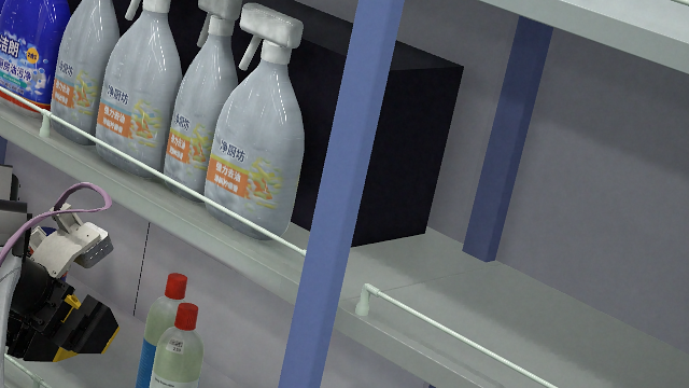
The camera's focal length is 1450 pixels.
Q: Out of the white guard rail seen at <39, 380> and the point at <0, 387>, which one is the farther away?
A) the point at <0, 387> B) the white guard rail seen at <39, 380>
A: B) the white guard rail seen at <39, 380>
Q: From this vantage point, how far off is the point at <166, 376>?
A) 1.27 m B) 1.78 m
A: B) 1.78 m
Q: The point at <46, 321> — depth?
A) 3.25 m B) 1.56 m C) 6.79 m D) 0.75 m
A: B) 1.56 m
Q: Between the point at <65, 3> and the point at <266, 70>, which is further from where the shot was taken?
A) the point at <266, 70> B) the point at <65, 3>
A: B) the point at <65, 3>
